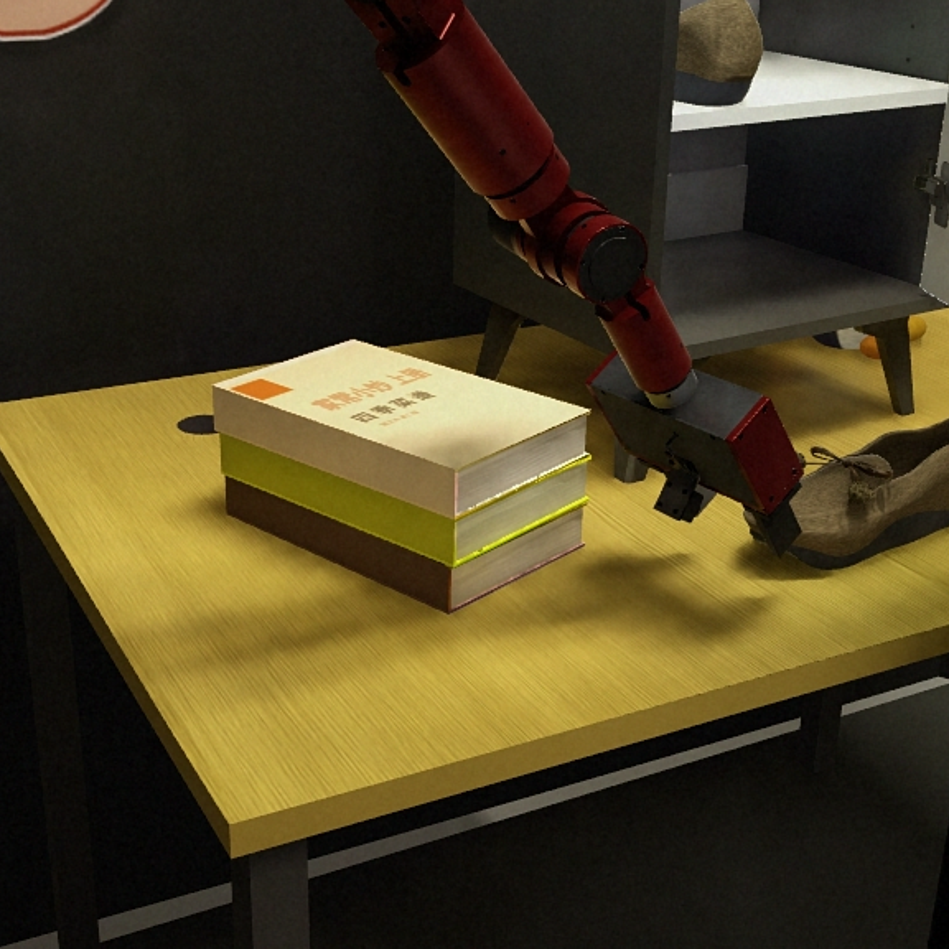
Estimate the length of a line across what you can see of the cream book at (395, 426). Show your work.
Real size ≈ 28.2 cm
Edges: (233, 378), (551, 473)
Size in the image = √((551 − 233)² + (473 − 378)²) = 332 px
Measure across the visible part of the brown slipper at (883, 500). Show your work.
Real size ≈ 9.2 cm
Edges: (871, 441), (894, 547)
Size in the image = √((894 − 871)² + (547 − 441)²) = 108 px
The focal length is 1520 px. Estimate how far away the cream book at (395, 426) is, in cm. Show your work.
Distance from the camera = focal length × real size / size in the image = 1520 × 28.2 / 332 = 129.1 cm
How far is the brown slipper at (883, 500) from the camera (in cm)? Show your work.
Distance from the camera = focal length × real size / size in the image = 1520 × 9.2 / 108 = 129.5 cm
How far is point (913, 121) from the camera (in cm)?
149.7
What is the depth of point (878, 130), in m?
1.537
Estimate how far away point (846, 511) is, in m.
1.213
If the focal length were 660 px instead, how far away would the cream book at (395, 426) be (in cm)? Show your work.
Distance from the camera = focal length × real size / size in the image = 660 × 28.2 / 332 = 56.1 cm
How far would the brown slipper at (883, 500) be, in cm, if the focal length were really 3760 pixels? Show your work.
Distance from the camera = focal length × real size / size in the image = 3760 × 9.2 / 108 = 320.3 cm
